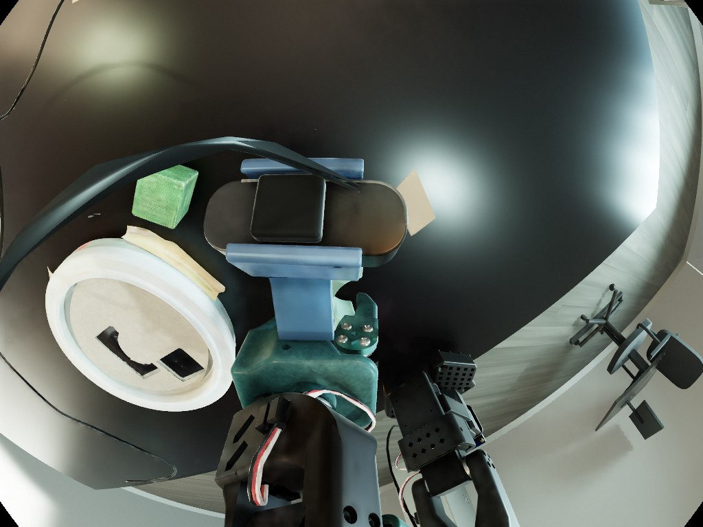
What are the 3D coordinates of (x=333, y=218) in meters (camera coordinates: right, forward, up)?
(-0.006, 0.094, 0.015)

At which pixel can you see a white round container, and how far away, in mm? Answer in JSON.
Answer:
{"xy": [110, 283], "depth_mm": 154}

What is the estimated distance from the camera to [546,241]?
9.73 inches

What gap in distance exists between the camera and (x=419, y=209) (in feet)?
0.663

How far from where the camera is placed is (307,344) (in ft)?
0.394

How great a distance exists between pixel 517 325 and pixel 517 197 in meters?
0.173

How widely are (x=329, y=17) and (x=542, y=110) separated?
0.172 metres

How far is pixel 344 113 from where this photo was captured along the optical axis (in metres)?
0.158

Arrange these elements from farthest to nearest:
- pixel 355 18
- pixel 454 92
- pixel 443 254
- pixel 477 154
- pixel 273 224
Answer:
pixel 443 254 → pixel 477 154 → pixel 454 92 → pixel 355 18 → pixel 273 224

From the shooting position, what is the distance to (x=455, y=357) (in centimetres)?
26.7

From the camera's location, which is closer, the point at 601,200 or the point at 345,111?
the point at 345,111

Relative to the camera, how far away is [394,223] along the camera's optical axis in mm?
94

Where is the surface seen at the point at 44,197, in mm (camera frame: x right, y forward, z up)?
(-232, 129, 50)

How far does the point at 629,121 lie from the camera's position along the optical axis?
0.189 metres

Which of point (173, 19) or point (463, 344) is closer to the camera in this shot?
point (173, 19)

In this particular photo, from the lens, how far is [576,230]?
0.250m

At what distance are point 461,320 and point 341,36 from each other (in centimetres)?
26.3

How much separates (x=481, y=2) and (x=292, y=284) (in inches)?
8.40
